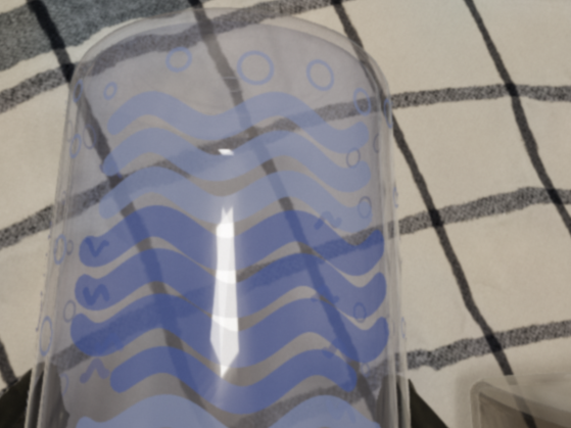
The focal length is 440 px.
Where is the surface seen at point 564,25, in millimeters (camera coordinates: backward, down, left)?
(-217, -90, -128)

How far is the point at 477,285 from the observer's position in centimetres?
19.7

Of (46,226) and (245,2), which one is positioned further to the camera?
(245,2)

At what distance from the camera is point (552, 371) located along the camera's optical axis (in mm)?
201

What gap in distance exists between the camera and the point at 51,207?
0.164m

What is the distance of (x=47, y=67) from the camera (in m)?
0.167

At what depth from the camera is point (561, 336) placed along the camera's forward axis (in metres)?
0.203

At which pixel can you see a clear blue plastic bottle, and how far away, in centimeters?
(253, 161), 6.2 centimeters

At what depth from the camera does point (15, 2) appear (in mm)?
167

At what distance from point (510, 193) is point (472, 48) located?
0.220 feet

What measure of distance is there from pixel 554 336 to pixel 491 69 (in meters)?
0.116

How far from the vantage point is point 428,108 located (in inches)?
7.87

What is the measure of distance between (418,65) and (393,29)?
0.065 ft

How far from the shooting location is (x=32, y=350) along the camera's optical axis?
0.159 metres

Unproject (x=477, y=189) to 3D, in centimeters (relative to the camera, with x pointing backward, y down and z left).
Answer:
(-20.1, -1.2, -8.0)

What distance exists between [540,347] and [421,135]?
0.098 meters
